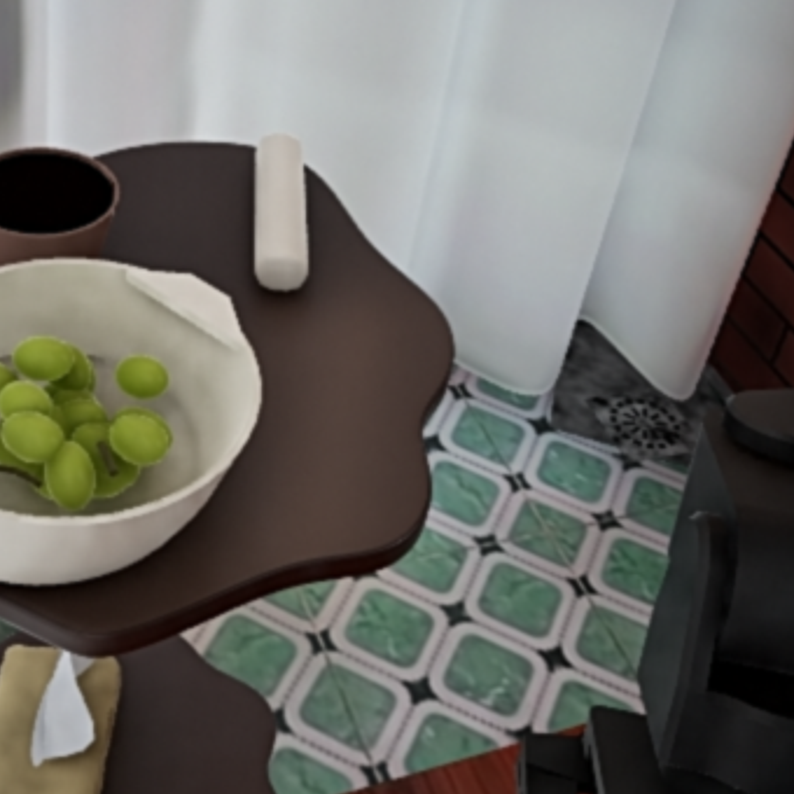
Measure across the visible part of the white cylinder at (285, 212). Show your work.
Real span ≈ 3.0 cm
Edge pixels: (255, 212), (305, 212)
Span in pixels = 305 - 255 = 50 px
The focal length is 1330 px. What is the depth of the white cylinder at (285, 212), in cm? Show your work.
Distance from the camera = focal length × real span / span in pixels = 1330 × 3.0 / 50 = 79.8 cm
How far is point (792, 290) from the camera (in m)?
1.574
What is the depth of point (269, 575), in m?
0.600
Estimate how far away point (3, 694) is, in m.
0.983
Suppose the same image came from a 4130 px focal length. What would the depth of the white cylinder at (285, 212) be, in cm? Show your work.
Distance from the camera = focal length × real span / span in pixels = 4130 × 3.0 / 50 = 247.8 cm
